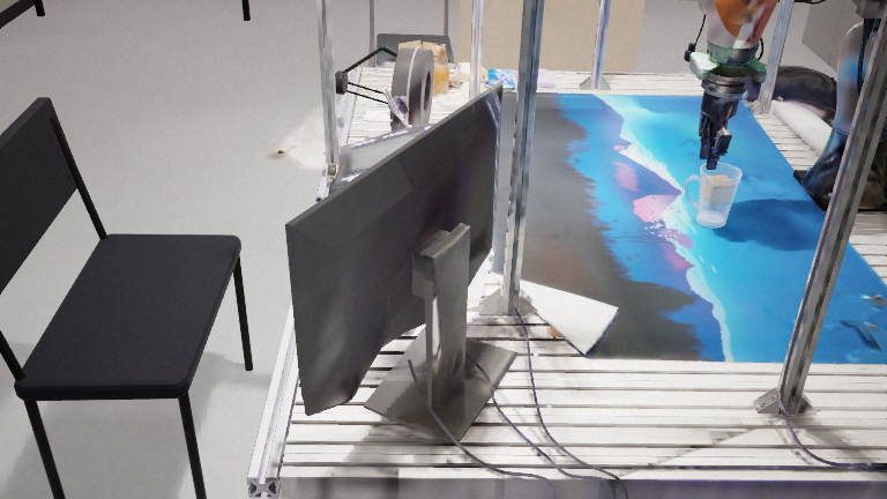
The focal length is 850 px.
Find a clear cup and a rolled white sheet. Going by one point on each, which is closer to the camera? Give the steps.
Clear cup: pixel (712, 211), depth ≈ 190.6 cm
Rolled white sheet: pixel (811, 128), depth ≈ 233.1 cm
Depths: 190.6 < 233.1
Closer: clear cup
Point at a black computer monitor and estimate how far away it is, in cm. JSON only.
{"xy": [395, 224], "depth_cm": 120.3}
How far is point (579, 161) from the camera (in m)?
2.218
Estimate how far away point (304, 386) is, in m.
1.155
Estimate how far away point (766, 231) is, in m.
1.924
